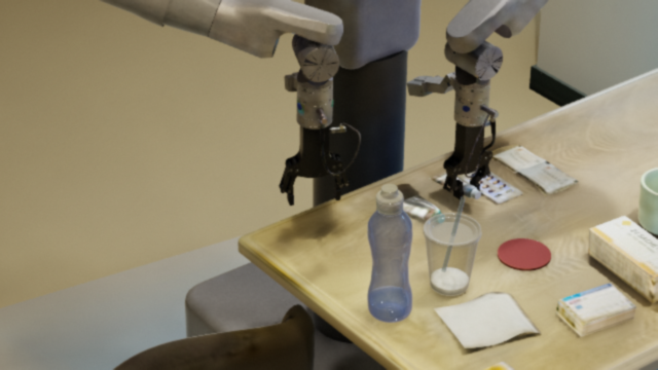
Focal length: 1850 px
(1) Q: distance between the clear plastic cup near x=442, y=265 and the spot at pixel x=613, y=263? In m, please. Leave out the unit.
Solution: 0.30
(2) Kindly provide the distance between the white napkin near x=468, y=319 and the translucent blue water bottle near x=382, y=232. In m, please. Leave out the unit.
Solution: 0.22
(3) Can you estimate how far the red coaster near x=526, y=261 is from the spot at pixel x=318, y=324? In m, please. Leave out the unit.
Solution: 0.69
(4) At what distance from the camera does the translucent blue water bottle near x=382, y=232 appear? In m, please. Leave out the unit.
Solution: 2.79
(5) Does the red coaster near x=526, y=261 appear closer to the camera than the spot at pixel x=318, y=324 in this picture?
Solution: yes
(6) Give me the range from the camera to the clear plastic cup near x=442, y=265. In m, please. Leave out the unit.
Solution: 2.91
(7) Depth reading at the white napkin near x=468, y=319? In m, please. Leave out the unit.
Solution: 2.89
